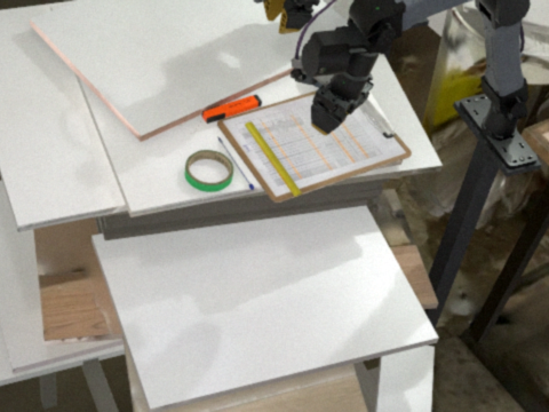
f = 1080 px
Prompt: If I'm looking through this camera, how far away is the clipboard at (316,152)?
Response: 2.08 m

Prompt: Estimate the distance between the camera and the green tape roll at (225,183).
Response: 1.98 m

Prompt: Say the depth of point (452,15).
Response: 3.01 m

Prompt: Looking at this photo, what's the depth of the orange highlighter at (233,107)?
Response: 2.11 m

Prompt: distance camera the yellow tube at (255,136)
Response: 2.08 m

